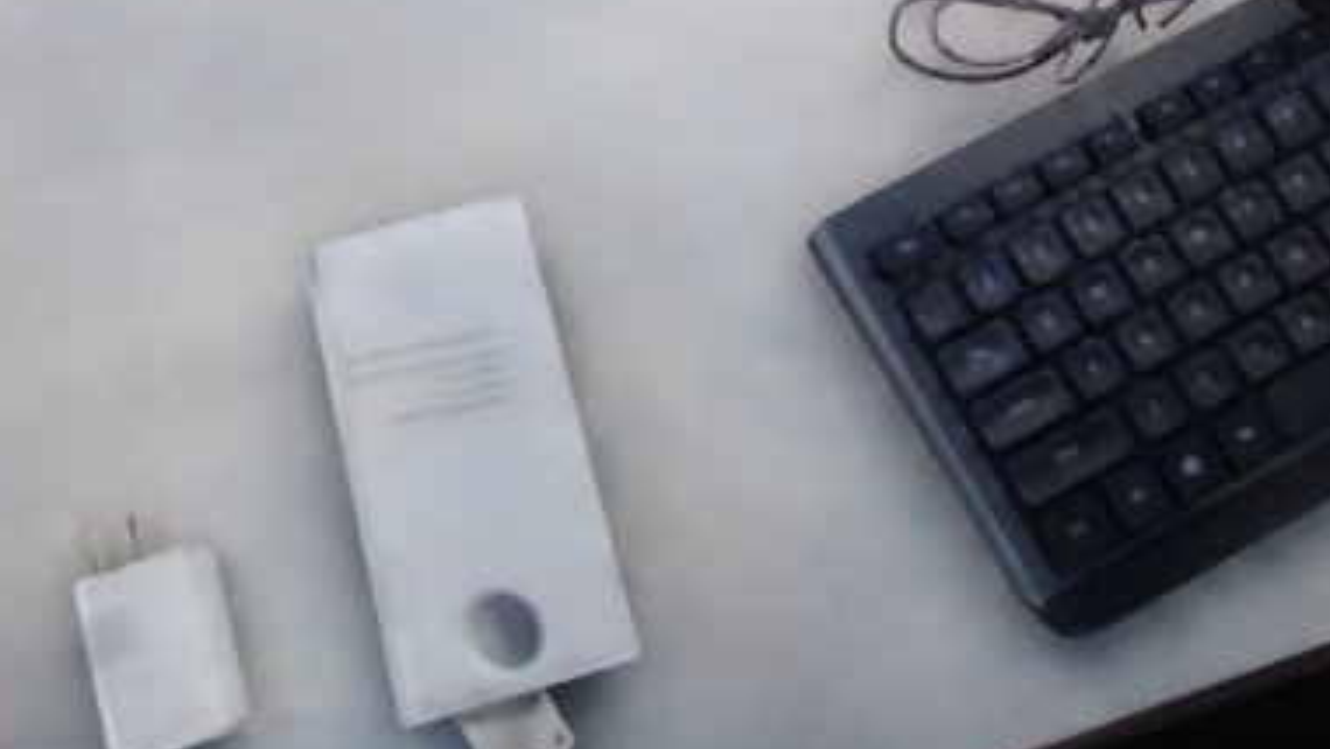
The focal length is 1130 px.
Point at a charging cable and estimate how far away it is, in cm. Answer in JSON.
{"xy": [523, 715], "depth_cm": 33.3}
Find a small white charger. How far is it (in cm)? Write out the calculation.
Location: (145, 666)
Endpoints: (129, 515), (182, 748)
Apparent size = sqrt((182 - 129)**2 + (748 - 515)**2) = 239 px
Real size ~ 7.0 cm
Depth = focal length * real size / apparent size = 1130 * 7.0 / 239 = 33.1 cm
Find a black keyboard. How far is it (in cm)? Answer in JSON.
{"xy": [939, 418], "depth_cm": 34.8}
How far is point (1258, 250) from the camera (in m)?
0.359
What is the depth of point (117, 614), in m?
0.328
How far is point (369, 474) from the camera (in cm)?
33.4
